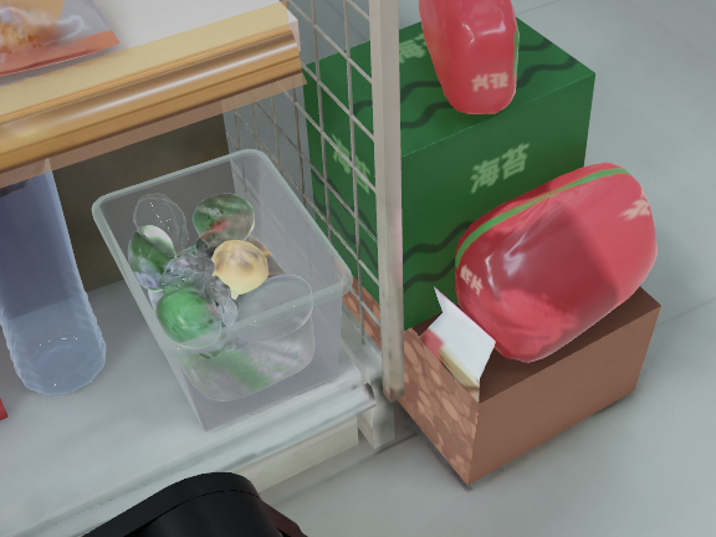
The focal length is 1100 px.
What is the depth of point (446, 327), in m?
0.960
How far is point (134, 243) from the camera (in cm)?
89.5
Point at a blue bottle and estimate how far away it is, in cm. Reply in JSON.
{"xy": [9, 218], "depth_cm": 80.5}
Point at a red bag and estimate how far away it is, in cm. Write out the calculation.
Pixel: (584, 246)
Edges: (517, 196), (599, 319)
Size in the image = √((599 − 517)² + (319 − 196)²) = 148 px
Real size ≈ 12.8 cm
Distance = focal length × real size ÷ size in the image = 1100 × 12.8 ÷ 148 = 95.1 cm
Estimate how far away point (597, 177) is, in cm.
97.0
